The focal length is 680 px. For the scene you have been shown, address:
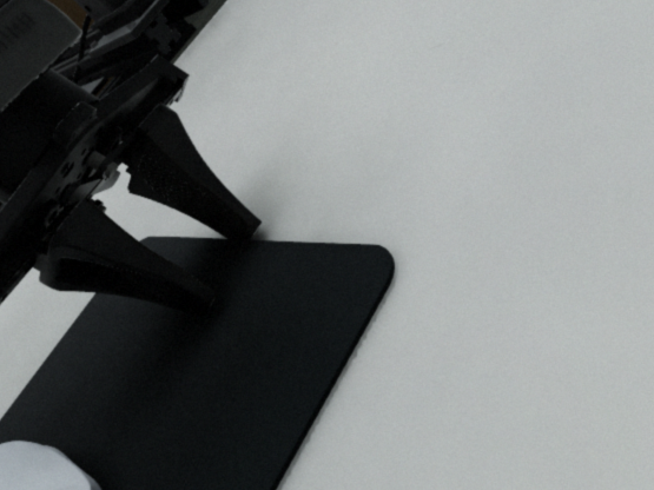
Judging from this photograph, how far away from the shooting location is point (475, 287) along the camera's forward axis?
0.741ft

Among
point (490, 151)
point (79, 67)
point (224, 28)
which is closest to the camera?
point (490, 151)

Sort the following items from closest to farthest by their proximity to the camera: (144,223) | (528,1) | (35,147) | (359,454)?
(359,454)
(35,147)
(528,1)
(144,223)

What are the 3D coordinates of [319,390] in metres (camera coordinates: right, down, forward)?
(-0.002, 0.051, 0.238)

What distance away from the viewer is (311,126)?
393 millimetres

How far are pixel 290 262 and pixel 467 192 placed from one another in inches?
3.46

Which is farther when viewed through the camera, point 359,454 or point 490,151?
point 490,151

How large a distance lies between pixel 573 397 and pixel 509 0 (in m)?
0.23

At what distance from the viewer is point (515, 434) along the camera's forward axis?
180mm

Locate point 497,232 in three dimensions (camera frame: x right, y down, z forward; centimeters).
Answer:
(6.0, -0.4, 23.6)

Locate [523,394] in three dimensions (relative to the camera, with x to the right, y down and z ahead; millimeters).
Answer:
(55, 42, 187)

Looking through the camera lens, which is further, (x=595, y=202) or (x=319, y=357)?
(x=319, y=357)

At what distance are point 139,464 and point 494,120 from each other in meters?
0.20

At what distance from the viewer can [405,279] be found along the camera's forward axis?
0.826 ft

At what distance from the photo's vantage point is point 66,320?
43.8cm

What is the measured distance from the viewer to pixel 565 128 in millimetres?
249

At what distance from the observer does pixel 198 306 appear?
31.8cm

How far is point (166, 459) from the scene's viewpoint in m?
0.27

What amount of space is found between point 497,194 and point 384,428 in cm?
9.6

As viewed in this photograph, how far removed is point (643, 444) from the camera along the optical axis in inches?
6.16

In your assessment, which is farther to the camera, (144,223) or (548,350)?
(144,223)

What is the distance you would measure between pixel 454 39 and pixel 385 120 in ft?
0.19

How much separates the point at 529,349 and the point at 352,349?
0.228ft
